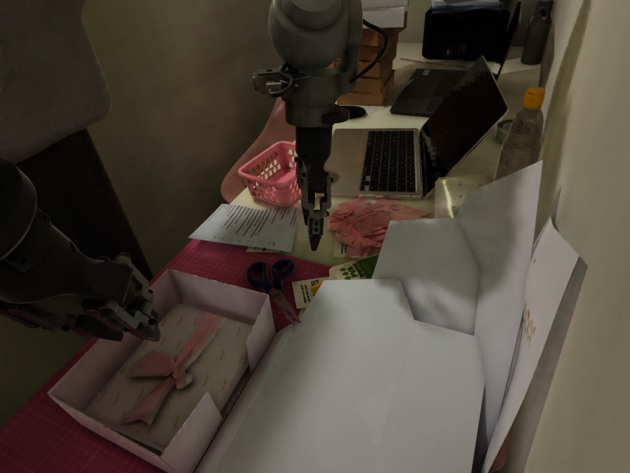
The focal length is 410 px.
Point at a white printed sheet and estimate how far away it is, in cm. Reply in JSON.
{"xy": [229, 230], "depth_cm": 76.1}
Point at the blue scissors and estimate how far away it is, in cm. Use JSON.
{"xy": [263, 284], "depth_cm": 61.2}
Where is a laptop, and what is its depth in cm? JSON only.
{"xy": [400, 173], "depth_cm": 87.5}
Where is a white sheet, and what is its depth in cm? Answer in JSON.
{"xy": [536, 324], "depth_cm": 34.1}
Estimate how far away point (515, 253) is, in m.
0.436
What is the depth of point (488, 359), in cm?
39.8
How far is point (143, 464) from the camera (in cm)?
45.4
